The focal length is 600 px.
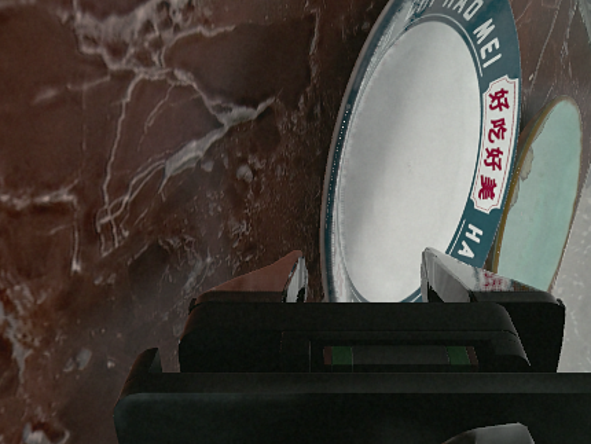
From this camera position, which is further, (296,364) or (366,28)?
(366,28)

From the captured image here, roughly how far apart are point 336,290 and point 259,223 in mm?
40

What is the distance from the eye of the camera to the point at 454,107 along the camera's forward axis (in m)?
0.331

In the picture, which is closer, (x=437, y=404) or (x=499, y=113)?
(x=437, y=404)

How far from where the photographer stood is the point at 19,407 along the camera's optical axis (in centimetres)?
17.1

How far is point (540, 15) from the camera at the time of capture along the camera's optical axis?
17.13 inches

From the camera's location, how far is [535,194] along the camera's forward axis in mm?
500

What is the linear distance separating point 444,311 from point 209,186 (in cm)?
10.6

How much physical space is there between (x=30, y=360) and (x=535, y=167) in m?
0.420

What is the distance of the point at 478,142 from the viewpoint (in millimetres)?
356

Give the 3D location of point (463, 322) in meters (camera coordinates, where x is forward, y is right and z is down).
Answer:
(0.125, 0.035, 0.021)

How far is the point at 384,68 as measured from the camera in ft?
0.858

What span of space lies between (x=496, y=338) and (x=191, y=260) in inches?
4.68

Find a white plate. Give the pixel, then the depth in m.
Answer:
[406, 168], 0.303 m

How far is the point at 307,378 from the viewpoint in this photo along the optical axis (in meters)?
0.113

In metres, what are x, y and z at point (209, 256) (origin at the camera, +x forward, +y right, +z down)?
(0.217, -0.030, 0.012)

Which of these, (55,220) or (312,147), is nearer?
(55,220)

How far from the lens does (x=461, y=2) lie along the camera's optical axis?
11.25 inches
